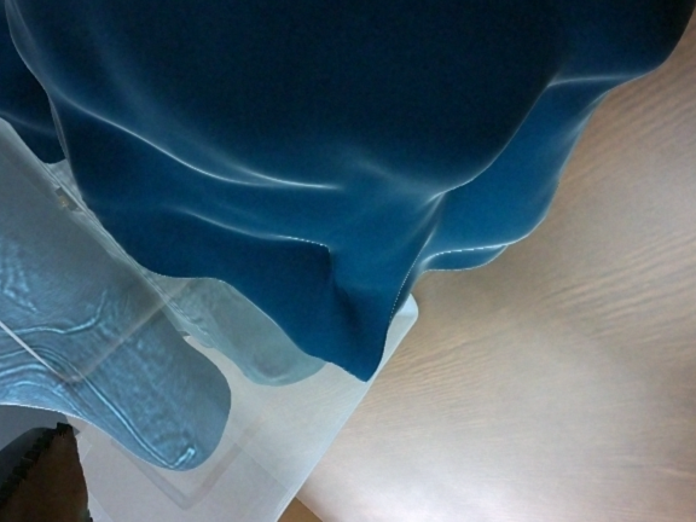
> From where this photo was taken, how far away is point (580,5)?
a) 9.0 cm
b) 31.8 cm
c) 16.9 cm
a)
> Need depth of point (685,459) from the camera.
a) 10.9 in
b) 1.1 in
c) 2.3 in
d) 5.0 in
a)
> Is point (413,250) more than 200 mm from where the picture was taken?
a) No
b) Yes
a)
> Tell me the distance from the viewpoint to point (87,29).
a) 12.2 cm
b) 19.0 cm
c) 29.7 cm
a)
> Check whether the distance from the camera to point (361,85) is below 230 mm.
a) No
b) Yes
b)
